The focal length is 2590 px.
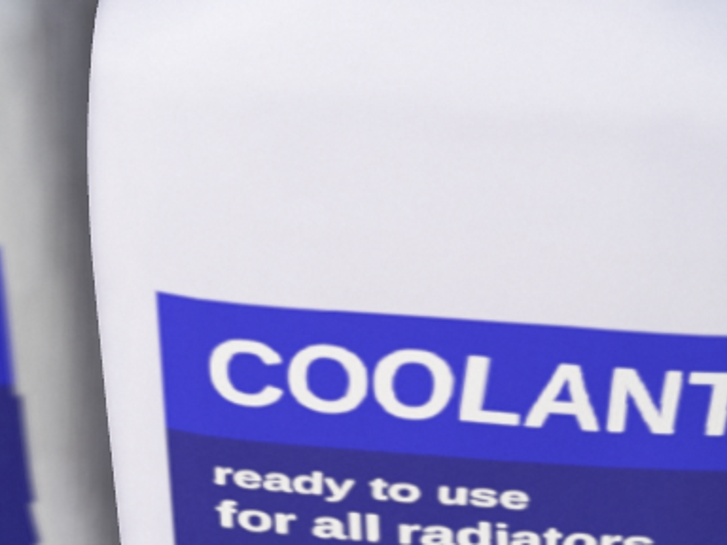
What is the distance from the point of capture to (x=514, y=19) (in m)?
0.35

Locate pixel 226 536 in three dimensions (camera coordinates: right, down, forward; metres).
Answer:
(-0.023, 0.044, 0.432)

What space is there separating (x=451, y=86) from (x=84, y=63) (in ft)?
0.22

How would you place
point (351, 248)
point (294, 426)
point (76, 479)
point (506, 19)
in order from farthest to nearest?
point (76, 479), point (294, 426), point (351, 248), point (506, 19)

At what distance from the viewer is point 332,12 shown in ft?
1.17

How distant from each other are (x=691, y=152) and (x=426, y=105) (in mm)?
38

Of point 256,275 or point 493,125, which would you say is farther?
point 256,275

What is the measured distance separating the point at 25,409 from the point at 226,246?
6.2cm

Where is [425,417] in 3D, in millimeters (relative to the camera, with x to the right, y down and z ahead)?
(10, 23, 406)

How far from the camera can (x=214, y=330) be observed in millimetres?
396

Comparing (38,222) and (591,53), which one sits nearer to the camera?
(591,53)

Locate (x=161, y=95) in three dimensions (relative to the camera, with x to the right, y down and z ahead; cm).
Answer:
(-2.9, -2.5, 36.7)

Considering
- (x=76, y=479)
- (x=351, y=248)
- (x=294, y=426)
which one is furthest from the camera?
(x=76, y=479)

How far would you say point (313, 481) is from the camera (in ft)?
1.38

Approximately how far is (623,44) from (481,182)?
3.0 cm

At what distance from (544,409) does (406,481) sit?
0.095 feet

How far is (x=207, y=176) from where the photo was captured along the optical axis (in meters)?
0.37

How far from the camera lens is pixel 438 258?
1.249ft

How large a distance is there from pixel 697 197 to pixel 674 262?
0.042ft

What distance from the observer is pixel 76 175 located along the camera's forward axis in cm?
40.0

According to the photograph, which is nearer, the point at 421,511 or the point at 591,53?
the point at 591,53

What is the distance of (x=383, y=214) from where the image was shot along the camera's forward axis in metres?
0.38

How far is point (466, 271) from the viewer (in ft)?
1.25
